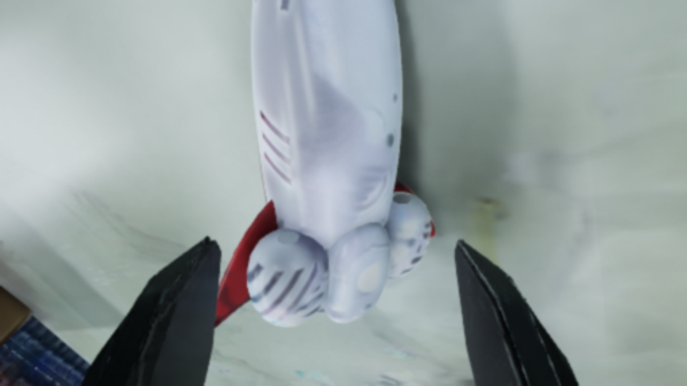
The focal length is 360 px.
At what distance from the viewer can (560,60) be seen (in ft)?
0.417

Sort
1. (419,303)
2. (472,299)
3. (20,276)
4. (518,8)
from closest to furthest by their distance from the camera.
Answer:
1. (472,299)
2. (518,8)
3. (419,303)
4. (20,276)

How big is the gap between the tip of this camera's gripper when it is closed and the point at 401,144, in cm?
7.2

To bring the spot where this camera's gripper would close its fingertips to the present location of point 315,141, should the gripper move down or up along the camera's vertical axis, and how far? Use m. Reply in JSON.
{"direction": "up", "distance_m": 0.033}

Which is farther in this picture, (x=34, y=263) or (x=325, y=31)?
(x=34, y=263)

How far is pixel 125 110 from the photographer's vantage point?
215 millimetres

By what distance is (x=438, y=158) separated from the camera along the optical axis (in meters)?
0.167

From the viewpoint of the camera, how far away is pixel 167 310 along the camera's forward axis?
84 millimetres

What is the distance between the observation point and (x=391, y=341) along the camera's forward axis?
0.906 feet

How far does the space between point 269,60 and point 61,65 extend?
0.176 m

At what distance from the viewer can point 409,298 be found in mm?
237

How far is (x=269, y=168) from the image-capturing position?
0.133m

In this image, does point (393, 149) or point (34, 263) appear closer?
point (393, 149)

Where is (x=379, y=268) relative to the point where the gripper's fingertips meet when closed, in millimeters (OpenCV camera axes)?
(17, 14, 27)

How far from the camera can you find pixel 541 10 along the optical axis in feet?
0.394

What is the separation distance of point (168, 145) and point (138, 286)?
205 millimetres

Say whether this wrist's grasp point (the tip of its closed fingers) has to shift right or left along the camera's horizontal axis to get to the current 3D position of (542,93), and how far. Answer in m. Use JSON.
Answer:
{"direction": "right", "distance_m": 0.078}

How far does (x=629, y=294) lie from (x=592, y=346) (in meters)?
0.049

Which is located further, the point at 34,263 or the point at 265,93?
the point at 34,263

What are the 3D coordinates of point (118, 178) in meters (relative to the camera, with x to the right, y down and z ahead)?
(-0.163, -0.010, 0.259)

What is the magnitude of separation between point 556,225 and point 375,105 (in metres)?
0.113

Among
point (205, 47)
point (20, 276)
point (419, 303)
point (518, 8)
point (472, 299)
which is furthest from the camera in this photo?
point (20, 276)

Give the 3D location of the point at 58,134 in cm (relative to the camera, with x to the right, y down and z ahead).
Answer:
(-20.0, -4.1, 24.9)

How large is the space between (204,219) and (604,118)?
0.778ft

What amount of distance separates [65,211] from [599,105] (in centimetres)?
38.4

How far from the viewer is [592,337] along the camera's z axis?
0.666ft

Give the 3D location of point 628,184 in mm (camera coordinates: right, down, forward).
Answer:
(116, -4, 145)
